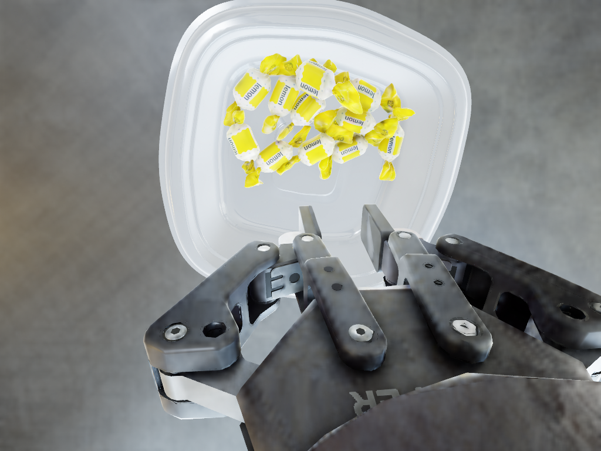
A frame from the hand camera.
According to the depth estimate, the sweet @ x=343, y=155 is 21.9 centimetres from the camera.
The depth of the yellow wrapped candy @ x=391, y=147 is 21.8 centimetres.
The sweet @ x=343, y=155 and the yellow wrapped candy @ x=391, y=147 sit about 3.4 centimetres from each other.
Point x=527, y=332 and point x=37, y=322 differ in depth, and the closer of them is point x=527, y=332.
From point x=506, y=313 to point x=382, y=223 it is 5.9 centimetres.
